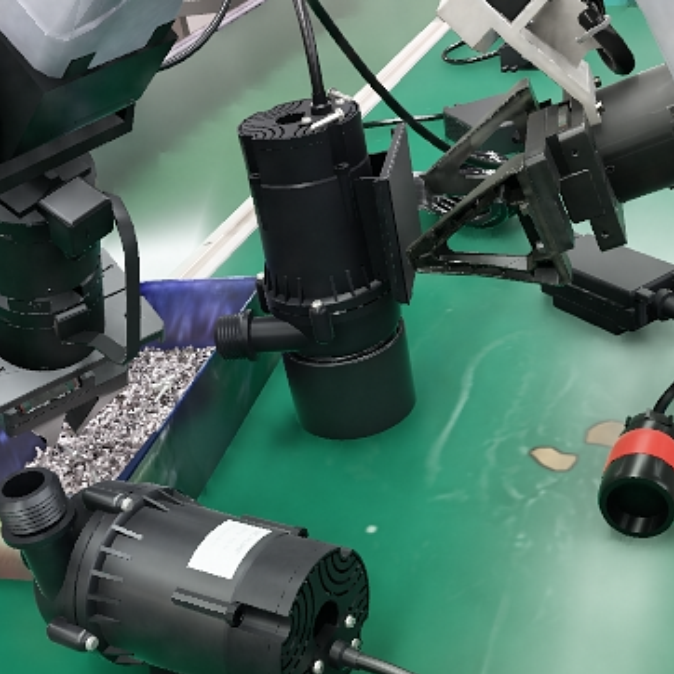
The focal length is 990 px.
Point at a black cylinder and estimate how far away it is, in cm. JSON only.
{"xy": [343, 386], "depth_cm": 55.4}
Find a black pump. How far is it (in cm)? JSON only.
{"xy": [347, 267], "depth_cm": 52.2}
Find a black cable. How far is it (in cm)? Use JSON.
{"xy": [375, 663], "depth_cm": 37.8}
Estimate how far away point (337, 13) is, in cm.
161.6
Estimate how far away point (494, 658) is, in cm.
42.0
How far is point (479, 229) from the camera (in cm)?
79.3
